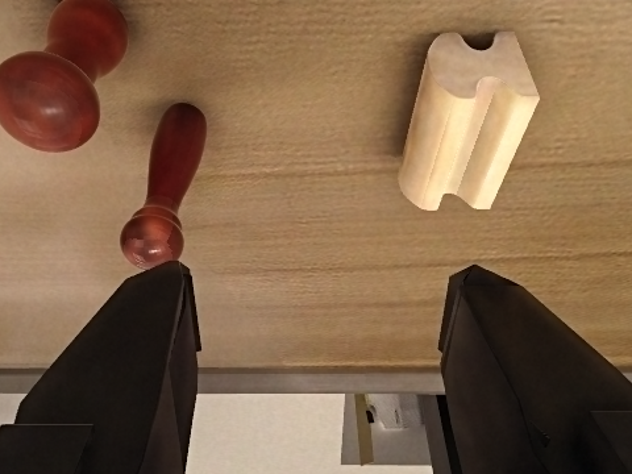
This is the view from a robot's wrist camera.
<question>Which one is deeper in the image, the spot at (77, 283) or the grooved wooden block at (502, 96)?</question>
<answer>The spot at (77, 283).</answer>
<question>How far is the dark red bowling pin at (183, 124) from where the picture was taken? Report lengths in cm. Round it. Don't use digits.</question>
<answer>Seventeen centimetres.</answer>
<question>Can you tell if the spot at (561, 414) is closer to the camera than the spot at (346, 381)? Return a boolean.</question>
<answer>True</answer>
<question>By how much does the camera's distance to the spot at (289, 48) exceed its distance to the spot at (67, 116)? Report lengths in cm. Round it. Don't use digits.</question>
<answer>Five centimetres.</answer>
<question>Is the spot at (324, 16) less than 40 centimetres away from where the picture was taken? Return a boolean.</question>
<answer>True</answer>
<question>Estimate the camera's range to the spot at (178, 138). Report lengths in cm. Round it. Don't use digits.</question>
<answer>Seventeen centimetres.</answer>
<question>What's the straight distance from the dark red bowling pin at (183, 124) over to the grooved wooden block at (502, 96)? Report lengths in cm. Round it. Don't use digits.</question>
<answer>Eleven centimetres.</answer>
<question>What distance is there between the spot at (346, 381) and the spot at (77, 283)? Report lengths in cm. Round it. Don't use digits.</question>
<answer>Nineteen centimetres.</answer>
